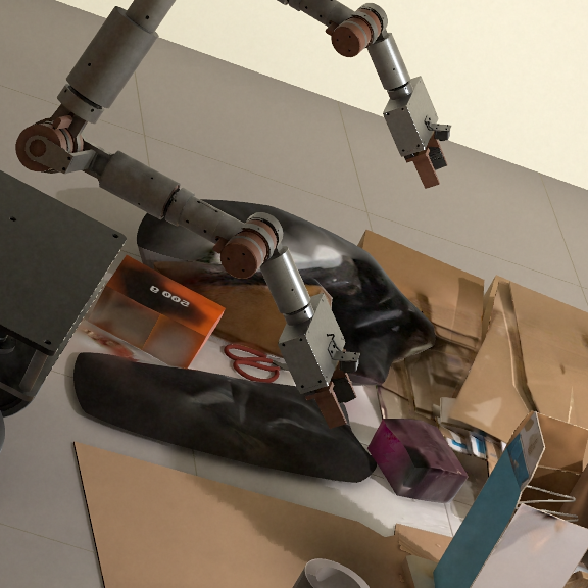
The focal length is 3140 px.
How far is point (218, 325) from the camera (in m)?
5.884
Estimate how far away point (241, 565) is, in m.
5.271
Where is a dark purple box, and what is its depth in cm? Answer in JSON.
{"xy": [420, 451], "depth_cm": 568.4}
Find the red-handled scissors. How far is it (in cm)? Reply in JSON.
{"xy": [275, 377], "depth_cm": 584.7}
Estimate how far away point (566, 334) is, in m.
6.117
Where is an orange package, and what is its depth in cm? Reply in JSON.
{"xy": [127, 312], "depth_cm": 571.8}
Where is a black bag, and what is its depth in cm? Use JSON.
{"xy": [223, 427], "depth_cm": 557.8}
